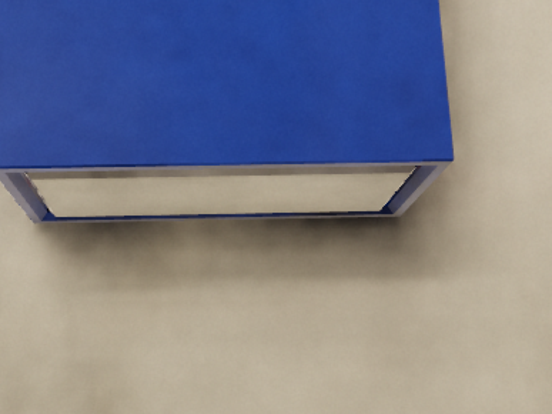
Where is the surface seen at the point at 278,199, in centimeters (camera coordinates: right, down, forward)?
(0.0, -0.1, 12.7)

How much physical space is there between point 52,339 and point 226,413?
0.103ft

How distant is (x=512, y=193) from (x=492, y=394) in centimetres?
3.5

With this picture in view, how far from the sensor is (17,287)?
133 millimetres

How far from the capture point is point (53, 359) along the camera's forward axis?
0.427 feet

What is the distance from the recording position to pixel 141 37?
4.47 inches

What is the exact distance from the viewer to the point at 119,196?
122mm

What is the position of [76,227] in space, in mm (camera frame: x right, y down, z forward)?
(-34, 4, 136)

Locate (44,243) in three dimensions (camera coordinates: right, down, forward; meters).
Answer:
(-0.039, 0.006, 0.135)

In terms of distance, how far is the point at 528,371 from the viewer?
137 mm

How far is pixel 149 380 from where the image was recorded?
5.15 inches

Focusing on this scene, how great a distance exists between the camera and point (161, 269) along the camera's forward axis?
0.446ft

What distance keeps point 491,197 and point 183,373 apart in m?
0.06

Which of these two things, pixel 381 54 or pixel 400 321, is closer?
pixel 381 54

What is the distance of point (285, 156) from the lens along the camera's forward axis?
0.363 feet

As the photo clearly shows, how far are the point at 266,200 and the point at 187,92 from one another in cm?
2.4

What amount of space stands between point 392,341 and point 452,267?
0.055 feet

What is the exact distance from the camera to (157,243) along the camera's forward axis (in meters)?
0.14

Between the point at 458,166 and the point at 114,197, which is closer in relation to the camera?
the point at 114,197
